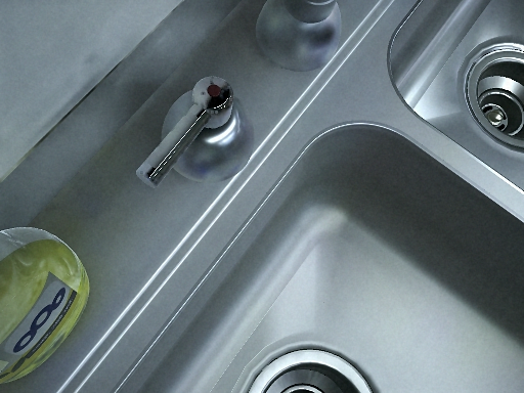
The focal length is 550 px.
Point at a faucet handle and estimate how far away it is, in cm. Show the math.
Location: (214, 111)
Opposite edges: (153, 187), (226, 81)
Apparent size = √((226 - 153)² + (187 - 81)²) = 129 px
Actual size ≈ 6.9 cm
Depth = focal length × actual size / apparent size = 550 × 6.9 / 129 = 29.4 cm
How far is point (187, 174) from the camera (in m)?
0.334
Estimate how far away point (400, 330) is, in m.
0.463
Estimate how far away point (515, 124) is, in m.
0.596
